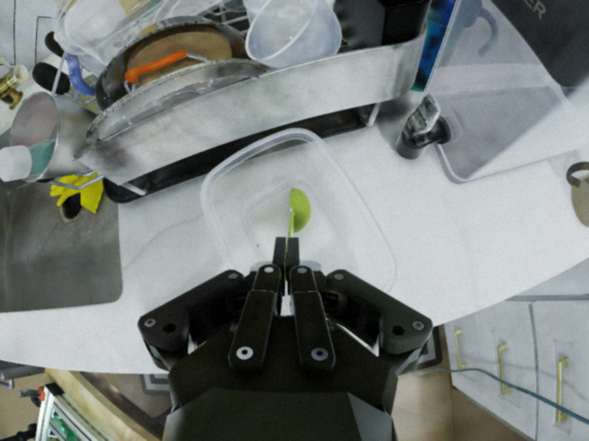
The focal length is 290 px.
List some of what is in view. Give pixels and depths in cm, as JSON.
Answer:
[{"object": "translucent cup", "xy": [308, 37], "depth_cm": 14.6}, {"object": "dish rack", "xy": [170, 133], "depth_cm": 19.4}]

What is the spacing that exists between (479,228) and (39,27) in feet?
2.77

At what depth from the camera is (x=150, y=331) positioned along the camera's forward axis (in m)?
0.10

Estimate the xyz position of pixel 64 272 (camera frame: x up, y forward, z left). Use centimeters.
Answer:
(-12.7, 54.0, 56.4)

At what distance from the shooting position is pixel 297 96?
0.644ft

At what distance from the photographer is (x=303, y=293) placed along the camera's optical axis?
0.12m

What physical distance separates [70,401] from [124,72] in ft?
2.22

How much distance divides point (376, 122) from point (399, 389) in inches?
46.04

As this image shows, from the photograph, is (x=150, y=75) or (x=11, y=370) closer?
(x=150, y=75)

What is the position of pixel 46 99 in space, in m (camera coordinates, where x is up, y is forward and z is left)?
(0.098, 0.156, 0.199)

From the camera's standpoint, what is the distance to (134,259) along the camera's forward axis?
0.929 feet

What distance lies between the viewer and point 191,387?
0.08 metres

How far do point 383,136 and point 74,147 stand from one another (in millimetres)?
292

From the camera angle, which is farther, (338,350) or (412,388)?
(412,388)

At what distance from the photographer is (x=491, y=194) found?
0.871 feet

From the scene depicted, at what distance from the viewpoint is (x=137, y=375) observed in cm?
112.8

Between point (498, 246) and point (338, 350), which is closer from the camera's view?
point (338, 350)

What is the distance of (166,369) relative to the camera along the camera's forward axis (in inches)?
4.29
